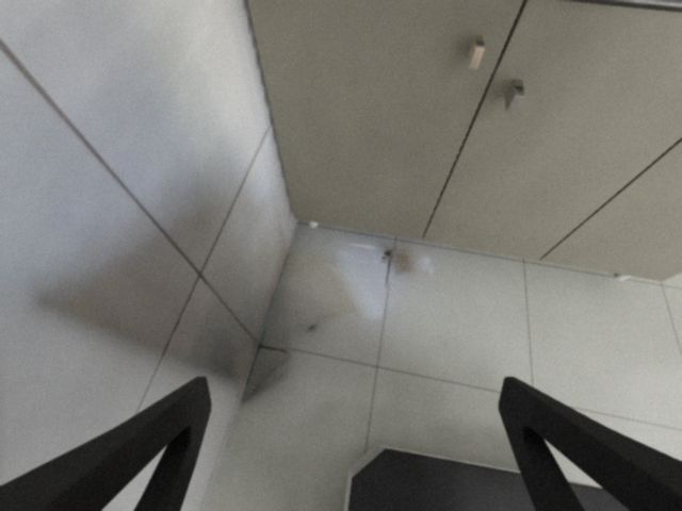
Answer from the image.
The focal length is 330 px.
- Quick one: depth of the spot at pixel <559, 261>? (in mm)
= 1026
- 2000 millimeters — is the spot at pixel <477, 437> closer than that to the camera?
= yes
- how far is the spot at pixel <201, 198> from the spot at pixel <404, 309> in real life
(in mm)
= 736
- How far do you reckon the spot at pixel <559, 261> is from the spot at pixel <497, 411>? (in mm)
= 501
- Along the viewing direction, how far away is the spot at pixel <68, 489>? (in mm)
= 56
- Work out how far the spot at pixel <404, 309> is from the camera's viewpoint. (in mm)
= 1072
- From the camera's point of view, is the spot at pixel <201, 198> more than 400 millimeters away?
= yes
